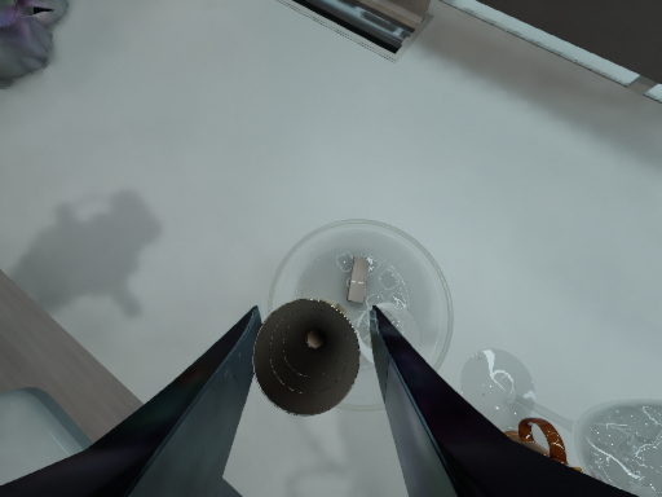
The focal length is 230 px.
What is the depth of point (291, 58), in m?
0.347
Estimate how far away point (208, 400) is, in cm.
6.6
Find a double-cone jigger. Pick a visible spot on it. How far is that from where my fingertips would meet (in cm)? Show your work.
Where the fingertips would meet: at (308, 316), depth: about 10.8 cm
Double-cone jigger: at (290, 357), depth: about 11.7 cm
Ahead = object depth - fingertip depth = 11.7 - 10.8 = 0.9 cm
Right of the fingertips: about -1.0 cm
Down from the fingertips: about 2.4 cm
Total distance = sqrt(ahead^2 + right^2 + down^2) = sqrt(0.9^2 + (-1.0)^2 + 2.4^2) = 2.8 cm
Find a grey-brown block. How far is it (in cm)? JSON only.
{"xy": [357, 271], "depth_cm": 25.8}
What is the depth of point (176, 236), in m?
0.285
